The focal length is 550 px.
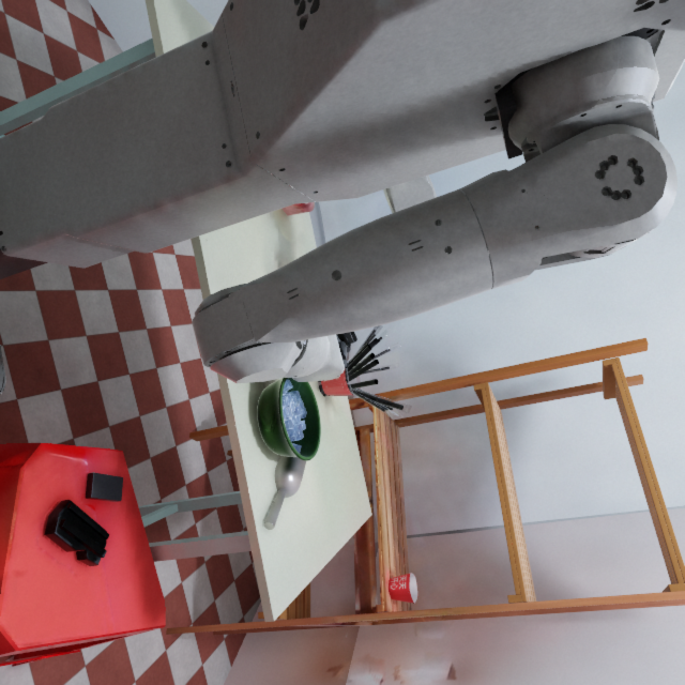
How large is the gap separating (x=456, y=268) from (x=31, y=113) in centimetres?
112.5

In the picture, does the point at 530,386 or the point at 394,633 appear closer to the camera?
the point at 394,633

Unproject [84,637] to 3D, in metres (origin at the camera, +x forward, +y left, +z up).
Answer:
(0.912, 0.425, -0.485)

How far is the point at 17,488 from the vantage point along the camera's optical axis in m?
0.863

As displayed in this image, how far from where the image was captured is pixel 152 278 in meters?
2.044

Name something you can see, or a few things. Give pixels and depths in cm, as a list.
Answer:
- red cup (408, 582): 153.3 cm
- black rectangular block (103, 485): 99.8 cm
- silver metal ice scoop (287, 472): 105.6 cm

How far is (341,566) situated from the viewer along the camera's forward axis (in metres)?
2.276

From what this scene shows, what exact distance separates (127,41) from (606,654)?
265.1cm

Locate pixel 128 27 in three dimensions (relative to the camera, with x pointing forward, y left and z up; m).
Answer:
(2.114, 0.814, 1.201)

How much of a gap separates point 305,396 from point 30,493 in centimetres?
51.2

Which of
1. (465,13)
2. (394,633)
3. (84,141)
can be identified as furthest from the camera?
(394,633)

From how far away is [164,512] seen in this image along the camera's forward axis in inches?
61.17

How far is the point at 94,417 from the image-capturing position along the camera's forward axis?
164.2 centimetres

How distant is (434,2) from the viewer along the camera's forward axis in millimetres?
413

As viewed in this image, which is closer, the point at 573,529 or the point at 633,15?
the point at 633,15

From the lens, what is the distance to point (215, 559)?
2.029 metres

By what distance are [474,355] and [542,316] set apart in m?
0.295

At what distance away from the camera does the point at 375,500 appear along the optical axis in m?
2.347
